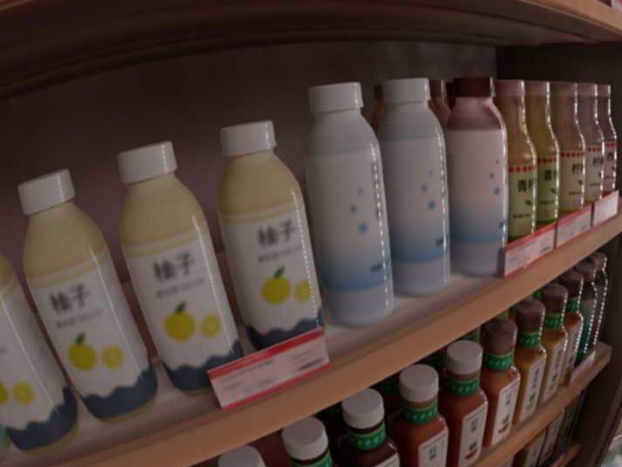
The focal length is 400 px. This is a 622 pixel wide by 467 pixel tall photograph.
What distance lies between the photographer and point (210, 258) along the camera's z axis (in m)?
0.258

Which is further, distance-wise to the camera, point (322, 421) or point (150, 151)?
point (322, 421)

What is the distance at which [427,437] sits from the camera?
39.4 centimetres

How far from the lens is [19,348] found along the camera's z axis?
0.671ft

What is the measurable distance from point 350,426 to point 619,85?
0.663 meters

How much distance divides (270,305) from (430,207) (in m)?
0.158

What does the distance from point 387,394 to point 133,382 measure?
1.022 feet

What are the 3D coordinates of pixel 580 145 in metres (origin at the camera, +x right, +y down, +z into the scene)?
(0.339, -0.117, 0.414)

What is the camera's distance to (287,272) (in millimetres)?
280

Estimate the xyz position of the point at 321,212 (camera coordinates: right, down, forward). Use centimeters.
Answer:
(0.8, -1.6, 30.3)

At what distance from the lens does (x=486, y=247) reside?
1.184ft

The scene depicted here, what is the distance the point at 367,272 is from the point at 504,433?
1.298 ft

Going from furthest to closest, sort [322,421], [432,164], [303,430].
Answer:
1. [322,421]
2. [303,430]
3. [432,164]

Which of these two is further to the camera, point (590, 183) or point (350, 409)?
point (590, 183)

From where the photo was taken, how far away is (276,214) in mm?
266

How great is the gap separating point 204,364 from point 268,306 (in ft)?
0.206

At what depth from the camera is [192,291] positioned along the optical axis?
0.249 metres

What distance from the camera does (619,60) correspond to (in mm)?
470

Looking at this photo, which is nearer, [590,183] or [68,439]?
[68,439]

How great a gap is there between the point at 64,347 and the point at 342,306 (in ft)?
0.713

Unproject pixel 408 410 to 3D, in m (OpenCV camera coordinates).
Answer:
(0.104, 0.194, 0.395)

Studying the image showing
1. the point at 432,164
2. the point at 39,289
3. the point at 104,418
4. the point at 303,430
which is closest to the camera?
the point at 39,289

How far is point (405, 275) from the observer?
1.165 feet
